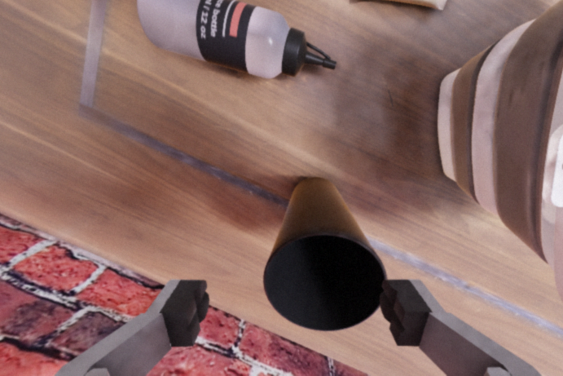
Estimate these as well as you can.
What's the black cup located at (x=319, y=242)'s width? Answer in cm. About 8.8 centimeters, judging by the image.
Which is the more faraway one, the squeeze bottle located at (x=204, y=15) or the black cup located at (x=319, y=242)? Looks like the black cup.
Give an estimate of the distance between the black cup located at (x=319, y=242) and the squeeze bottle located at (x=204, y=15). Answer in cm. Roughly 27.5 centimeters.
